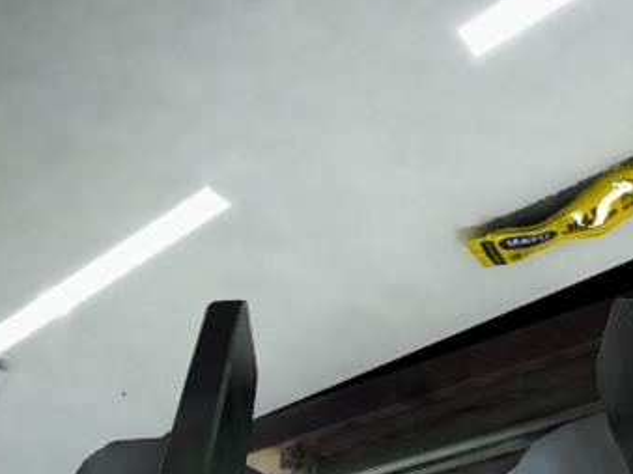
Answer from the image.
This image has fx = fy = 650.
does the spot at pixel (x=23, y=390) exceed 0.3m in distance from the camera yes
Estimate the distance that separates the spot at pixel (x=126, y=237) and the yellow sauce packet at (x=602, y=211). (in m) A rough figure will do. approx. 0.22m
Find the depth of the yellow sauce packet at (x=602, y=211). (in m) A rough figure will do. approx. 0.28m
what depth is the spot at pixel (x=126, y=237) at
(in m) A rough figure will do. approx. 0.31m
Which of the spot at pixel (x=258, y=49) and the spot at pixel (x=510, y=226) is the camera farther from? the spot at pixel (x=510, y=226)
Range to the spot at pixel (x=6, y=204), in m? A rough figure will do. approx. 0.29m
